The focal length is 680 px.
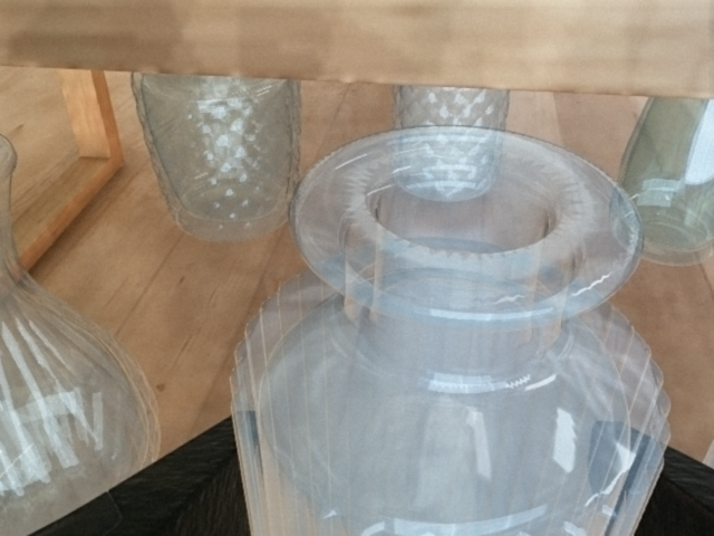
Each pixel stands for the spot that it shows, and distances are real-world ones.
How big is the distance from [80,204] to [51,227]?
0.089ft

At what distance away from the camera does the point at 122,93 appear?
0.463 meters

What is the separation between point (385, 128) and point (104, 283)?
0.198m

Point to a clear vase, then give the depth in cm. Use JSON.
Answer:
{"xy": [434, 305], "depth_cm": 5.8}

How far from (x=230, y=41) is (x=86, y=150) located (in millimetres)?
323

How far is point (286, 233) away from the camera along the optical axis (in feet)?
1.060

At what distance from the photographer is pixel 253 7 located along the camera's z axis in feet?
0.230

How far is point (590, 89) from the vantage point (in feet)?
0.230

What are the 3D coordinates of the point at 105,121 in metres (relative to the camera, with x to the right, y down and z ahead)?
(-0.132, -0.077, 0.356)

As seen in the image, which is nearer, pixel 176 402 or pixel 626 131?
pixel 176 402

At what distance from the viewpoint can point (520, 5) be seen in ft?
0.217

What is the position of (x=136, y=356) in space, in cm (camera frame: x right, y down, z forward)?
(-8.3, 3.3, 25.7)

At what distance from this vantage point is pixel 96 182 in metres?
0.351

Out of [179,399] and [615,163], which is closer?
[179,399]

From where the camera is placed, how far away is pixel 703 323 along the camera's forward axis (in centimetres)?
27.0

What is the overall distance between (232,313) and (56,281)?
8.2 cm

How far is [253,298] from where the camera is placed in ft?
0.932

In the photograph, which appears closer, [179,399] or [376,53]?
[376,53]
